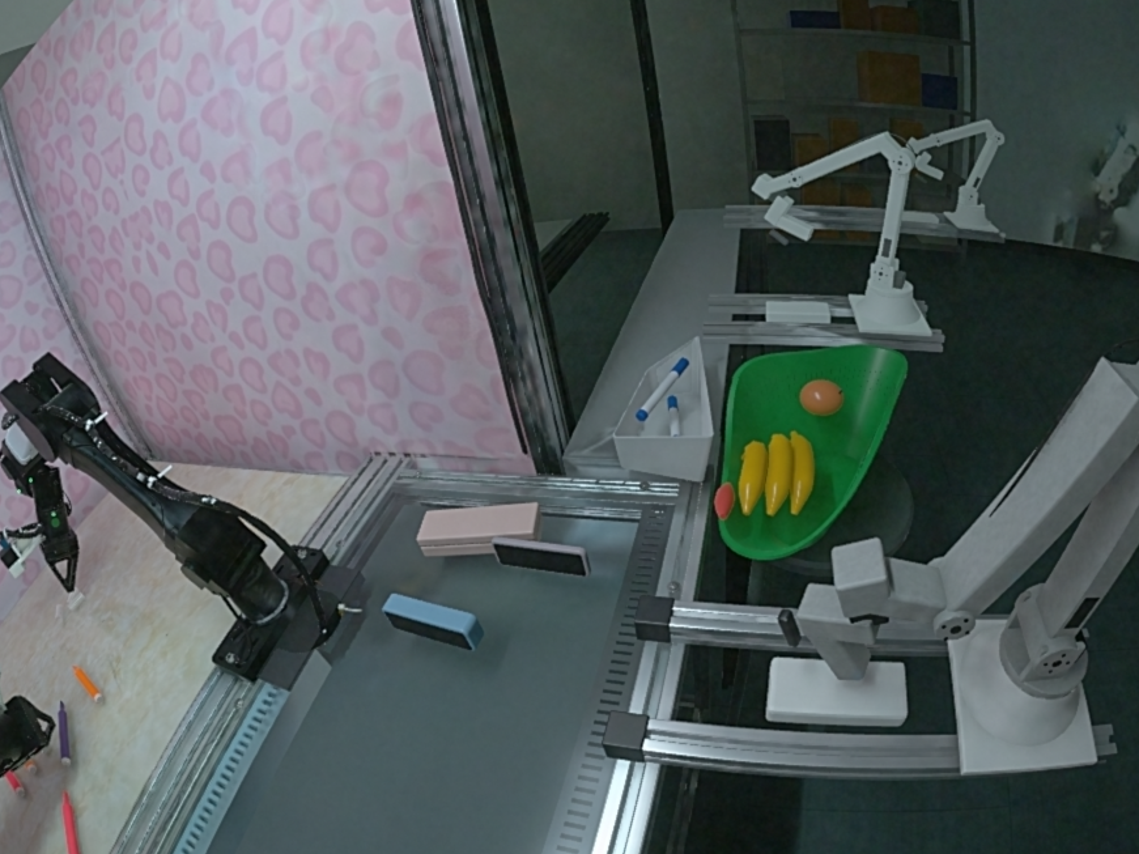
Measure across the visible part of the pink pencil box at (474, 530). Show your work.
Actual size ≈ 14.9 cm
Edge pixels: (417, 535), (542, 525)
Size in pixels = √((542 - 417)² + (535 - 525)²) = 125 px
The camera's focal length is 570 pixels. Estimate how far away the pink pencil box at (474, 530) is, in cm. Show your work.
Depth = focal length · actual size / size in pixels = 570 · 14.9 / 125 = 67.9 cm
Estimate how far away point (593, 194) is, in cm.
177.3
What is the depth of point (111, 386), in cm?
94.6
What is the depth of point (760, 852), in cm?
93.7
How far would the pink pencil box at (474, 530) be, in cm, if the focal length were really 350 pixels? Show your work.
Depth = focal length · actual size / size in pixels = 350 · 14.9 / 125 = 41.7 cm
